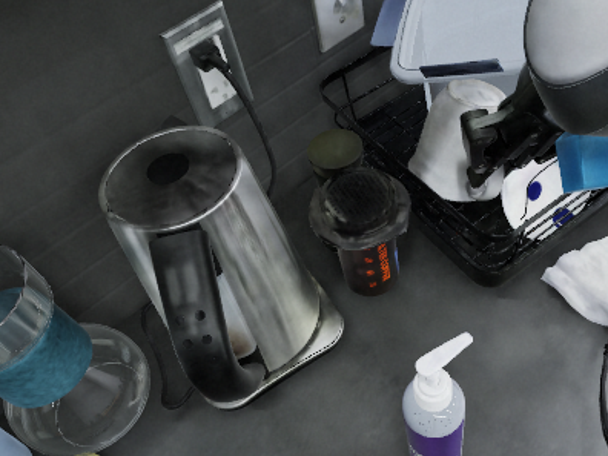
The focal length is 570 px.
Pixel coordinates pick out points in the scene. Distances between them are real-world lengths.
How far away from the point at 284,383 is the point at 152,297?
0.17 metres

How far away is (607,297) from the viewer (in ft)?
1.85

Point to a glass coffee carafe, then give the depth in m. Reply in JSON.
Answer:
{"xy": [89, 369], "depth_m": 0.542}

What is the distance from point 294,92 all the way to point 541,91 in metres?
0.44

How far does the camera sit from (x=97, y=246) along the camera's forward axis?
0.61 meters

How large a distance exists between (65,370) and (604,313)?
0.52m

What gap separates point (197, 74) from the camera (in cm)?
57.7

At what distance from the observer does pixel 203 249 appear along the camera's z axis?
429mm

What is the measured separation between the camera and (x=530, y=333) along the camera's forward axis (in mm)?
570

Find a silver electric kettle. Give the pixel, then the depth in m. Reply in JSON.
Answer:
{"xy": [171, 215], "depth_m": 0.440}

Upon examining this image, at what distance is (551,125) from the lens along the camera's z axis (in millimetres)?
417

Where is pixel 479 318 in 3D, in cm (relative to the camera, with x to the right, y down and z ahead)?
(19.0, 9.8, 59.3)

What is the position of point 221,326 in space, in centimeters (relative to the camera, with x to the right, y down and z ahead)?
(-5.8, 7.3, 42.4)

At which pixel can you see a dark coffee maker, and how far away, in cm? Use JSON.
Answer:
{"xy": [367, 235], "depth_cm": 54.3}

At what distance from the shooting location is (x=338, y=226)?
0.54 meters

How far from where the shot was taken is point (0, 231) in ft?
1.77
